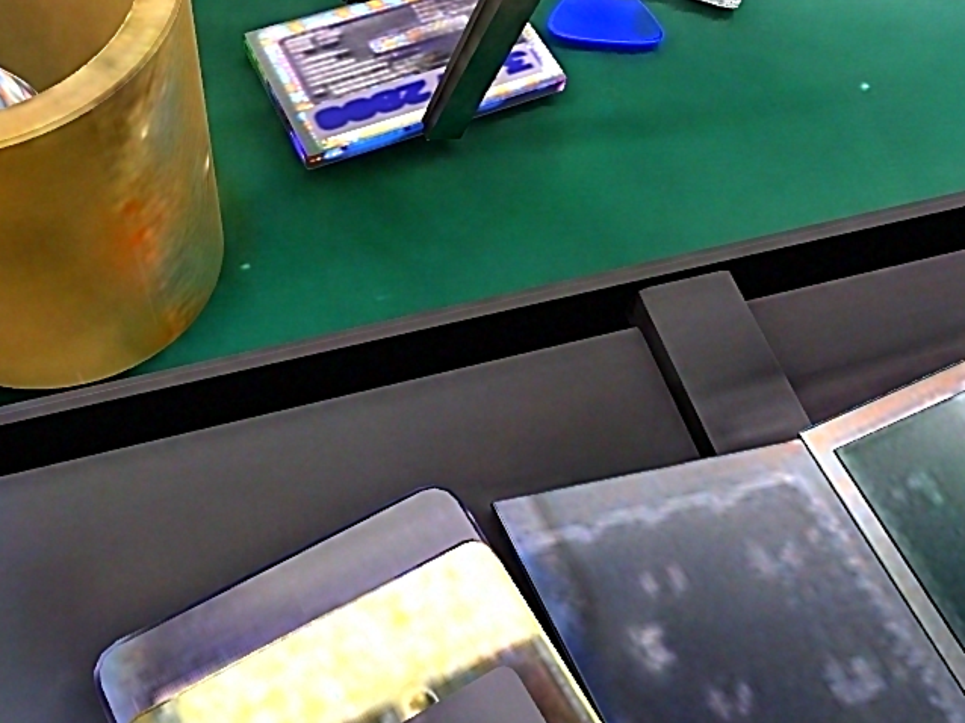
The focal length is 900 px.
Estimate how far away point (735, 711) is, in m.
0.139
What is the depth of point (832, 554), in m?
0.146
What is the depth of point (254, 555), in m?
0.153
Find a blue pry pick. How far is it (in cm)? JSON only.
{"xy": [637, 27], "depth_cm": 29.4}
